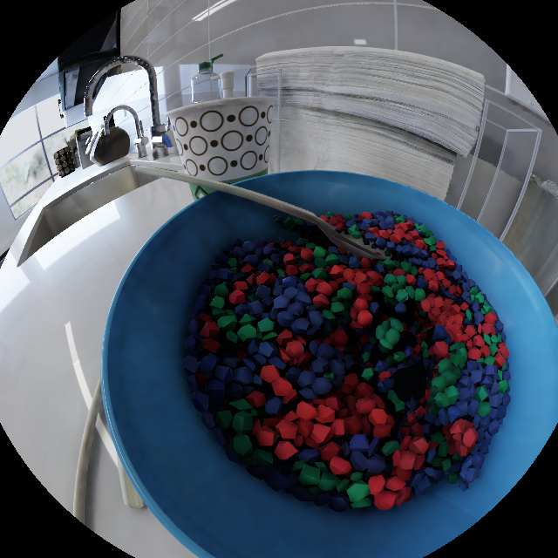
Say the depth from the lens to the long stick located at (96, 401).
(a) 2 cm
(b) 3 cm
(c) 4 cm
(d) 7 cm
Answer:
(d)
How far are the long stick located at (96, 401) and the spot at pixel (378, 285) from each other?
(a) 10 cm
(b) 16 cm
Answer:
(b)
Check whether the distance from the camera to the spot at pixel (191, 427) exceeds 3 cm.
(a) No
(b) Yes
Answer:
(b)
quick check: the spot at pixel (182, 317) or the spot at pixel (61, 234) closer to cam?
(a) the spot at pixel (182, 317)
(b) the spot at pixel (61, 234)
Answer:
(a)
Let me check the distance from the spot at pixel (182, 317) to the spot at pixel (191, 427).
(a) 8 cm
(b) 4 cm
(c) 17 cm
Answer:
(b)
